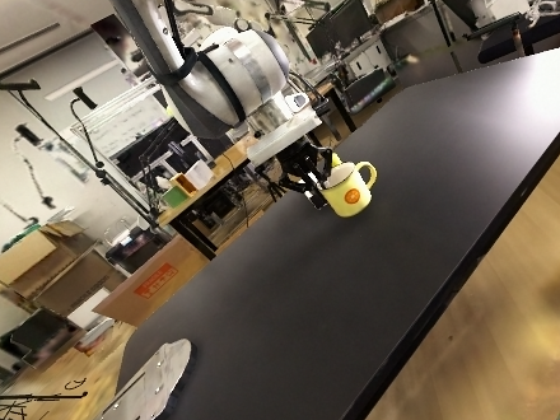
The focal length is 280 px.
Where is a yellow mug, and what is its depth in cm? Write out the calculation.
Pixel: (348, 190)
Edge pixels: (329, 202), (374, 168)
Span in the image = √((374 − 329)² + (202 − 168)²) = 56 px
Physical span ≈ 12.3 cm
Distance from the camera = focal length × physical span / span in the image = 280 × 12.3 / 56 = 61.5 cm
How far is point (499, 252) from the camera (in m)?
1.197
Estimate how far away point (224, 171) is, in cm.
170.4
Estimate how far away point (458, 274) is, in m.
0.405
